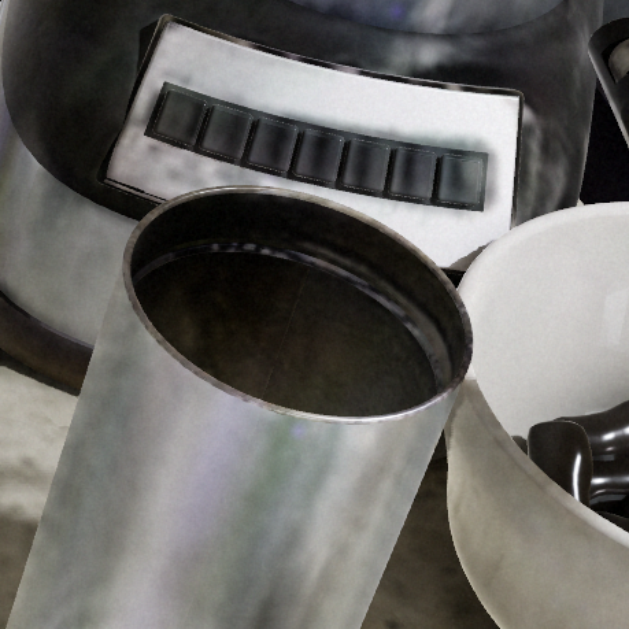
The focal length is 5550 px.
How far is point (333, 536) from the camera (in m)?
1.211
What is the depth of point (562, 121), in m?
1.488
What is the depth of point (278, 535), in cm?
120.5
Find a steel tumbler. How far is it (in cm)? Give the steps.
Position in the image: (317, 344)
Edge pixels: (82, 387), (416, 491)
Size in pixels = sqrt((416 - 82)**2 + (491 - 387)**2) = 350 px
True size ~ 7.7 cm
Depth = focal length * true size / size in pixels = 5550 * 7.7 / 350 = 122.1 cm
